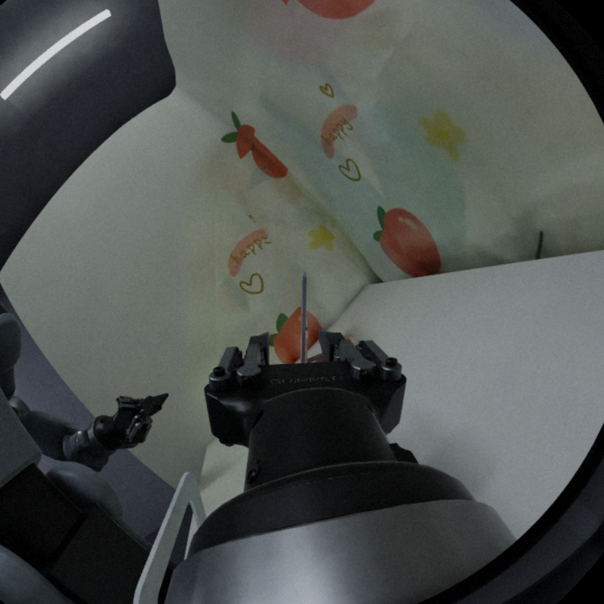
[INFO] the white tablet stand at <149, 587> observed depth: 3.0 in
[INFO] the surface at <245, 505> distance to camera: 1.5 in
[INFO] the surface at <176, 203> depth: 24.9 in
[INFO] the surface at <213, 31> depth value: 13.7 in
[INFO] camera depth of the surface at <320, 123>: 17.9 in
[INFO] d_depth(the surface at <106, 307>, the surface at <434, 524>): 22.5 in
